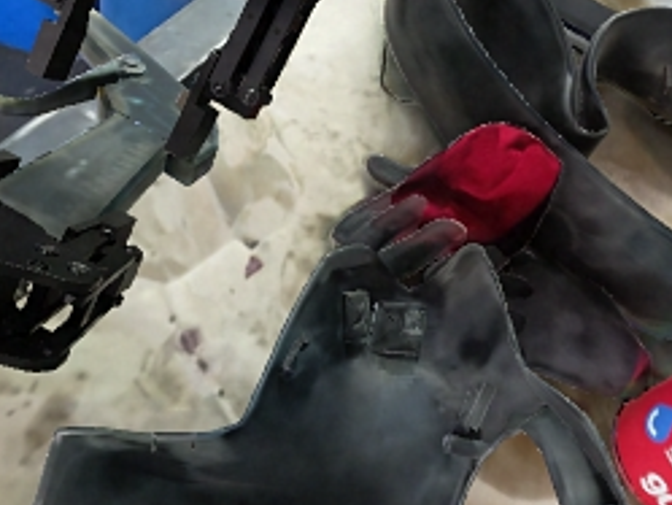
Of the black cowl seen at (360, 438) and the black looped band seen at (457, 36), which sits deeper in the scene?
The black looped band
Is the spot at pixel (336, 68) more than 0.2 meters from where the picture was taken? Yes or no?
Yes
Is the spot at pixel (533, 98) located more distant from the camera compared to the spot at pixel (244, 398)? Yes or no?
Yes
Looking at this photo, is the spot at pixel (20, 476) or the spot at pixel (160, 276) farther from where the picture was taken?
The spot at pixel (160, 276)
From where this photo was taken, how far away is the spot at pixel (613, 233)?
0.426 meters
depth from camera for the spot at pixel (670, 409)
0.371 meters
